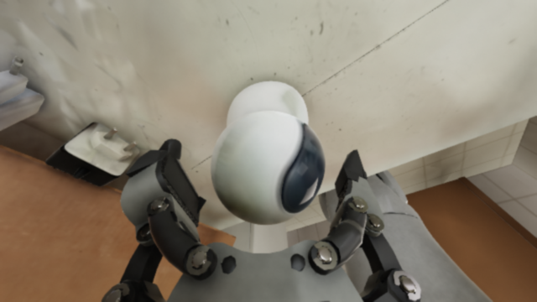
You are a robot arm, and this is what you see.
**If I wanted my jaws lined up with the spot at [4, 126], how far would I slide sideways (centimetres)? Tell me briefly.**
Roughly 22.1 cm to the left.

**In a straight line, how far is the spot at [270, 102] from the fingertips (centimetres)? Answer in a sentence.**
The fingertips are 3.8 cm from the spot at [270, 102].

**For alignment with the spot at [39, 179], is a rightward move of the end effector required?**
No

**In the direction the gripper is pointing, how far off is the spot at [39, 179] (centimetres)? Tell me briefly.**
Looks like 0.7 cm.

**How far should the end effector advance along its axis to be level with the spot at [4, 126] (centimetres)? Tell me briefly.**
2.0 cm along the approach axis.

